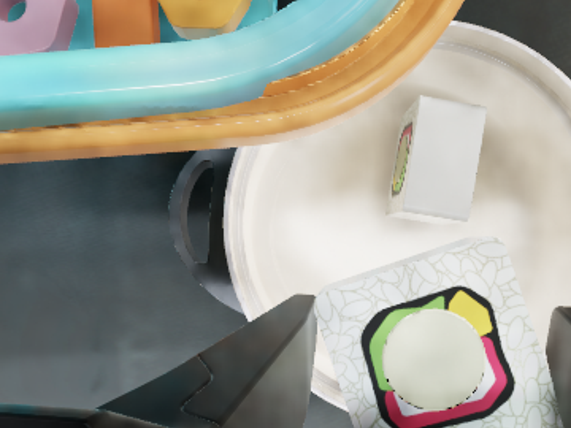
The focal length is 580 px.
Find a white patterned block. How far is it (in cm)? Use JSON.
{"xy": [424, 382], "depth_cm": 10.5}
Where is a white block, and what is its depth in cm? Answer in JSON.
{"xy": [443, 183], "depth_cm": 18.0}
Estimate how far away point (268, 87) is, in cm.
10.0
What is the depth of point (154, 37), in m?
0.20
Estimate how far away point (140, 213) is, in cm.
21.8
